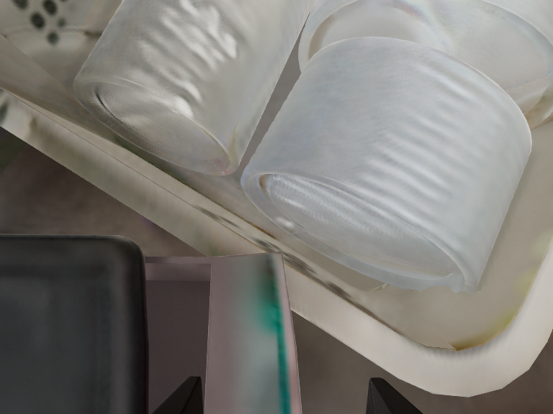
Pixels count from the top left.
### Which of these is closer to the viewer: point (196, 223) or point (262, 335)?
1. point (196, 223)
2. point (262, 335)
2

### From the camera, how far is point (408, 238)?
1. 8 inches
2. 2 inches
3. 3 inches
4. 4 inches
1

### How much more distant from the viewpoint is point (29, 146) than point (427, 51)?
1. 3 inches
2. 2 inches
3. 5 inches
3

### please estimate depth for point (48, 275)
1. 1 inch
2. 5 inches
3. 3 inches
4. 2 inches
2

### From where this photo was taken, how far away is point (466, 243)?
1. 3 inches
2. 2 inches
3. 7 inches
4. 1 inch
3

